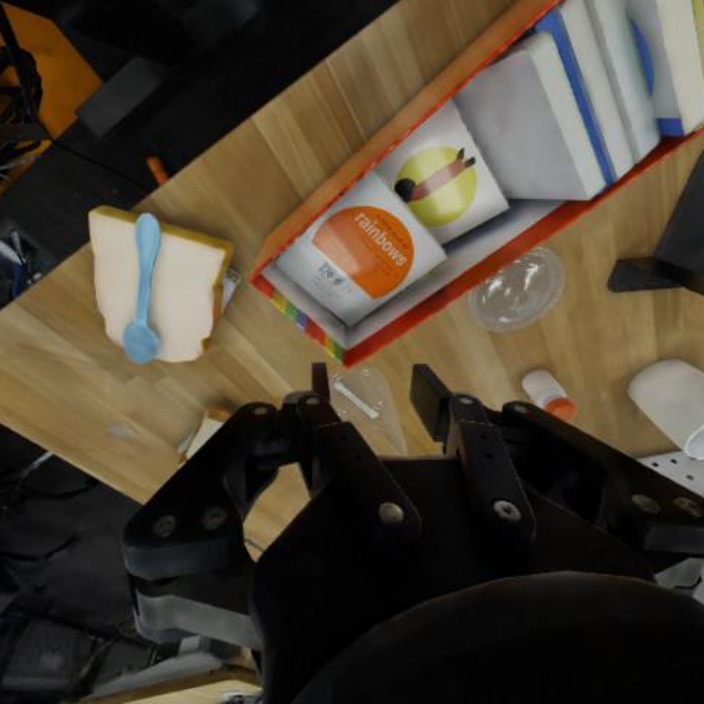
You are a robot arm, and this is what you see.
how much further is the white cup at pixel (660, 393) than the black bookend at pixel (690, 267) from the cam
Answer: 5.9 cm.
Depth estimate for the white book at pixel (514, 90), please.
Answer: 16.8 cm.
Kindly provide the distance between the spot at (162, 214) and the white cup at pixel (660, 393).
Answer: 55.3 cm.
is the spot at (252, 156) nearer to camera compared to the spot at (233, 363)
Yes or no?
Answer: Yes.
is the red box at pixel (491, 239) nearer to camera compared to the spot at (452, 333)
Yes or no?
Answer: Yes.
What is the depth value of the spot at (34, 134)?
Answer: 35.3 cm.
